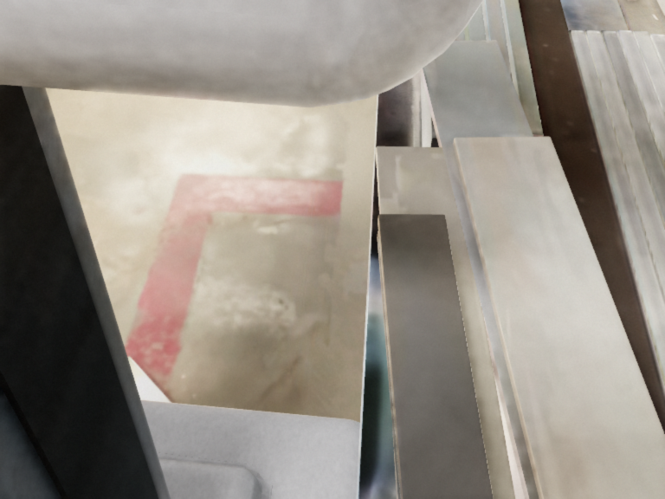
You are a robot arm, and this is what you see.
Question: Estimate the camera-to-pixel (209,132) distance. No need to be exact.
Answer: 170 centimeters.

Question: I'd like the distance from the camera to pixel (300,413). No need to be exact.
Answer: Looks like 121 centimeters.

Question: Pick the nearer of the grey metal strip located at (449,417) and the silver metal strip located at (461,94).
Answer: Should be the grey metal strip.

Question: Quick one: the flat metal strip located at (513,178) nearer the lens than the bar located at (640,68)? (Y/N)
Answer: Y

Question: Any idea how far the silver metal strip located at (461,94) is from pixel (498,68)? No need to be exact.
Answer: That's roughly 3 centimeters.

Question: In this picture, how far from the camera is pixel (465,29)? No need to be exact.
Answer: Close to 47 centimeters.

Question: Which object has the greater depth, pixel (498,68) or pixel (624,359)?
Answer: That's pixel (498,68).

